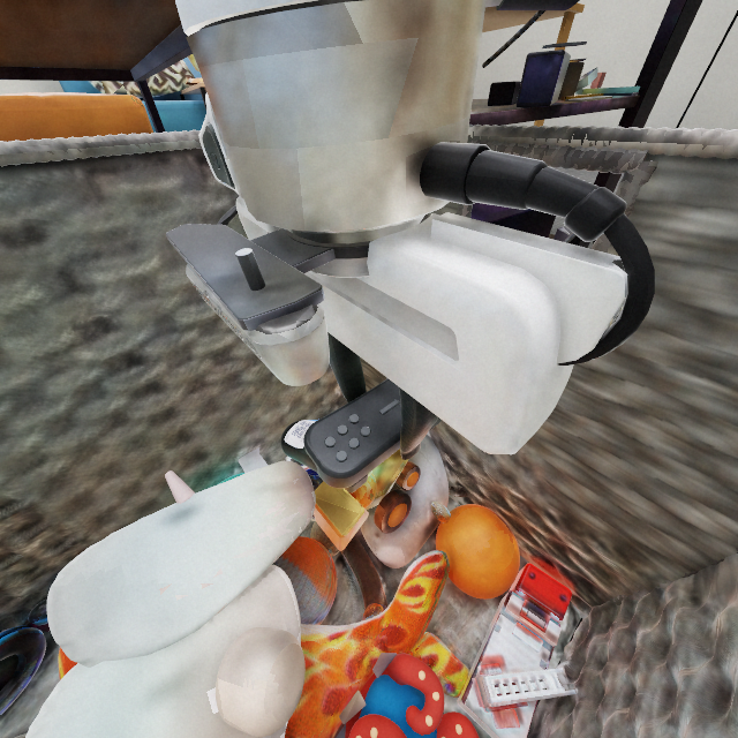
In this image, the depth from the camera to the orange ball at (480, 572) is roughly 0.254 m.
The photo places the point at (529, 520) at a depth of 0.284 m.
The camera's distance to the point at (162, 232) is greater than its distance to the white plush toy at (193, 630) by 0.036 m.
